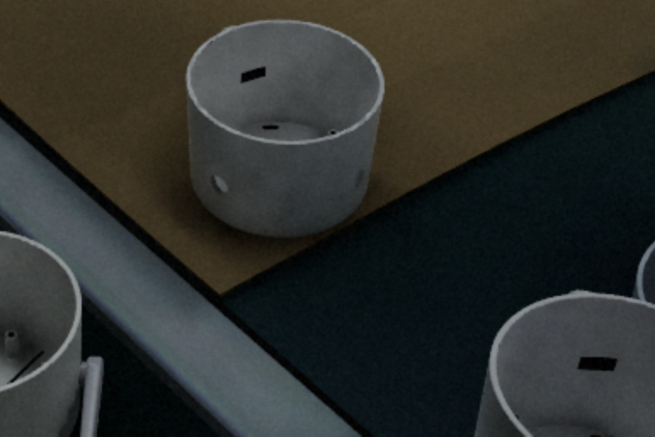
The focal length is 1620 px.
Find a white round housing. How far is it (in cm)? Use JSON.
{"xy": [290, 82], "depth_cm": 76.8}
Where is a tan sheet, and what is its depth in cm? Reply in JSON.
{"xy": [470, 16], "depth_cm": 85.8}
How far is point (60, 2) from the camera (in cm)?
85.6
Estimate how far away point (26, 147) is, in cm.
77.2
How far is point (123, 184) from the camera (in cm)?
74.7
